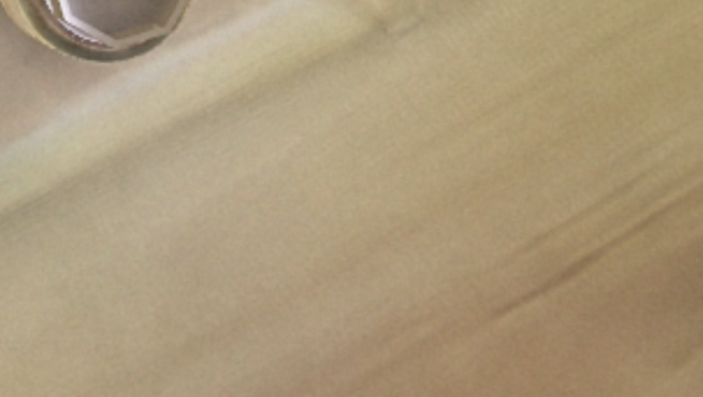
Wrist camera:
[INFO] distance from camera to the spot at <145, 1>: 351 mm.
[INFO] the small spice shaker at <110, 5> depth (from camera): 350 mm.
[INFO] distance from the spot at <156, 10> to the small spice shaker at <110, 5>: 9 mm.
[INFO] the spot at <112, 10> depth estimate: 350 mm.
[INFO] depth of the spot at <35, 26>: 353 mm.
